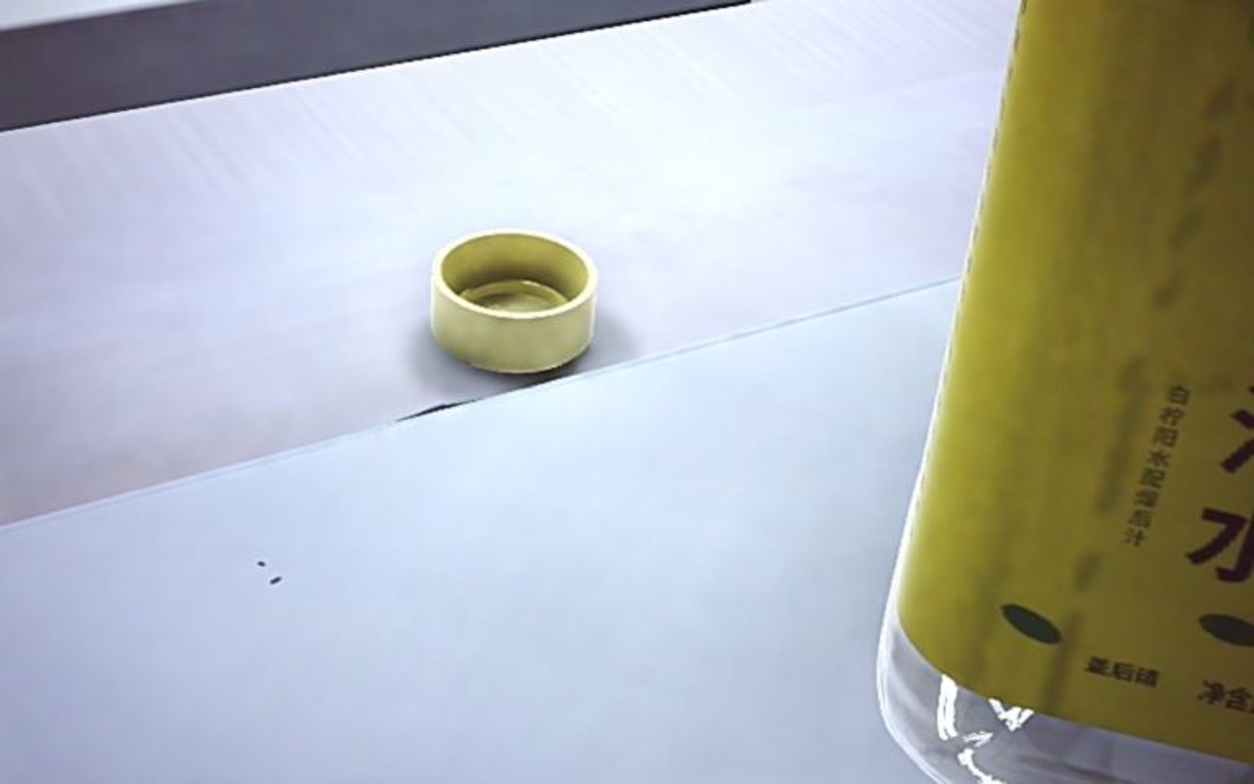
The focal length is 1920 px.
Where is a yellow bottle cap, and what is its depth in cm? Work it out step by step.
Pixel: (506, 280)
Opposite edges: (431, 300), (595, 300)
Apparent size = 595 − 431 = 164 px
Physical size ≈ 3.1 cm
Depth = focal length × physical size ÷ apparent size = 1920 × 3.1 ÷ 164 = 36.3 cm
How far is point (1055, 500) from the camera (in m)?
0.18
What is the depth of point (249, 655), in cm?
21.6
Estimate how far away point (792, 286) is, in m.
0.39
